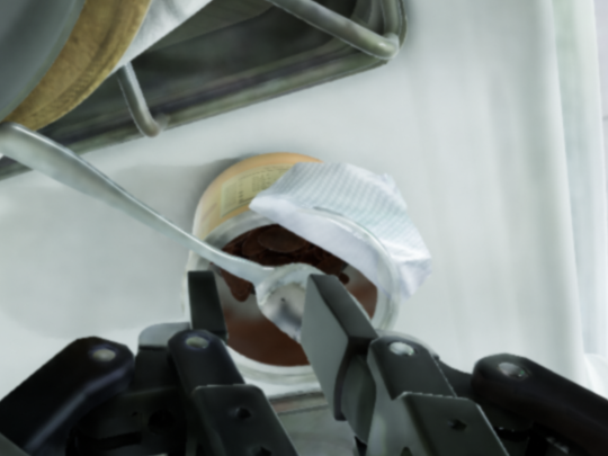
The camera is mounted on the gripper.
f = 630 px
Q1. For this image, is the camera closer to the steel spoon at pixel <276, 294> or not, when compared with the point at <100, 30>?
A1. No

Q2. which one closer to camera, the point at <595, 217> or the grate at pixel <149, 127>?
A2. grate at pixel <149, 127>

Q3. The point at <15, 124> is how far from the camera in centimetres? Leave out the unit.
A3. 19.0

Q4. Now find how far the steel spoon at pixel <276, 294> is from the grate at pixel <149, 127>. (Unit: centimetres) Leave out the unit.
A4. 8.8

